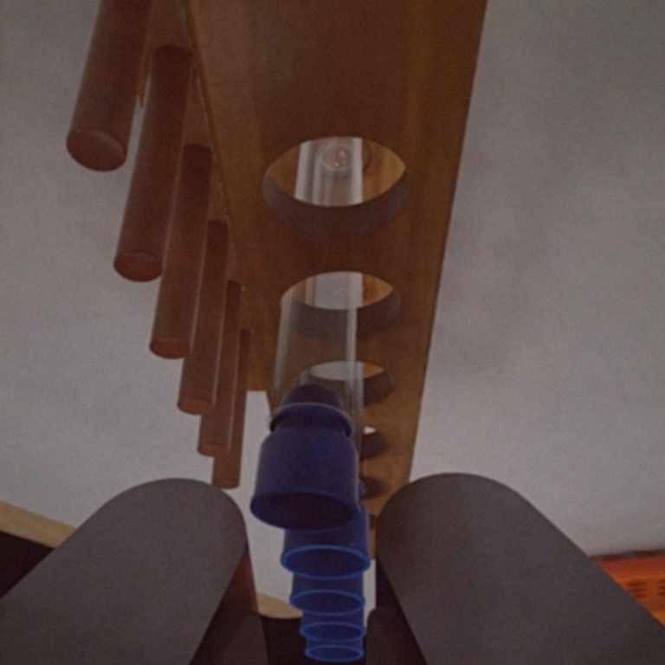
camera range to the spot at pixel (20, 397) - 34.4 centimetres
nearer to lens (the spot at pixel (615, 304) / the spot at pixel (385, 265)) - The spot at pixel (385, 265)
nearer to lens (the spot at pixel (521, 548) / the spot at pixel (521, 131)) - The spot at pixel (521, 548)
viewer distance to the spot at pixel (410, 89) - 9.6 centimetres
